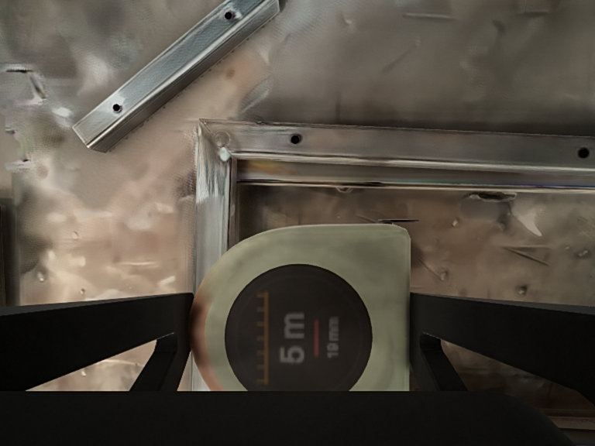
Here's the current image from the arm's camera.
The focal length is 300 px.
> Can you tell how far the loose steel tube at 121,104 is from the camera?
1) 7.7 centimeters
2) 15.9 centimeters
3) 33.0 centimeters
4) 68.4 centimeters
2)
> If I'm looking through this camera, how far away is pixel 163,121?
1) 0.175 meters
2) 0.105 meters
1)
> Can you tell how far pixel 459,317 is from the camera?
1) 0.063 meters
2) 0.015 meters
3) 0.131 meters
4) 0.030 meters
1)
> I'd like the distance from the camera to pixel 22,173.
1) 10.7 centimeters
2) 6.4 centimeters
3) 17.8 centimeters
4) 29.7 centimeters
3)
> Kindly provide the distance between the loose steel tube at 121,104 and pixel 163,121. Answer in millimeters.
22 millimeters
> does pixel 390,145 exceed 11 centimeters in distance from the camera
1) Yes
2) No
1)
